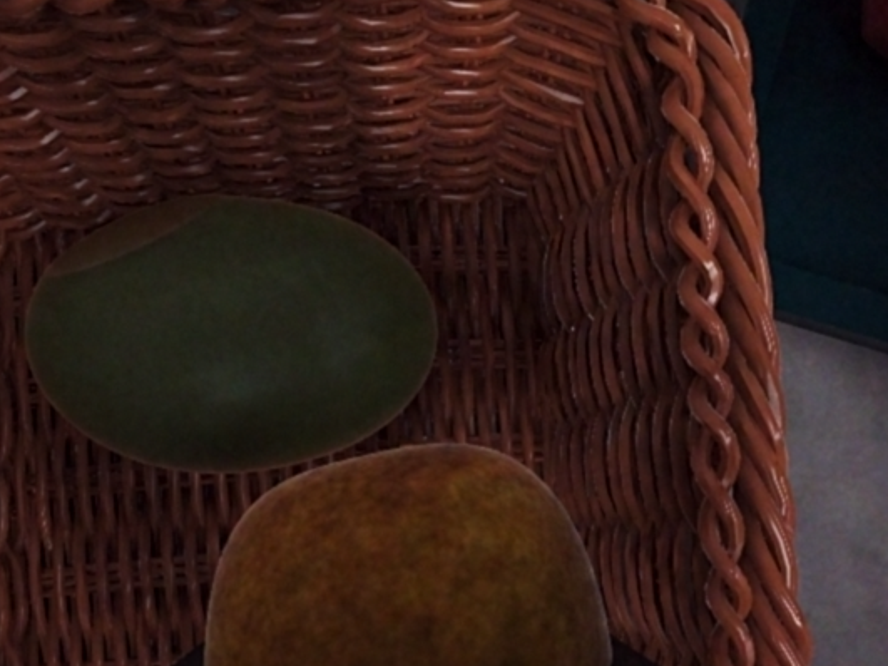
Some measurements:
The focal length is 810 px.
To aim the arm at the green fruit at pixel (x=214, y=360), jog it 1.3 inches left and 1.6 inches up.
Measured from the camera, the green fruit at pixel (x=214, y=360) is 5.7 inches away.
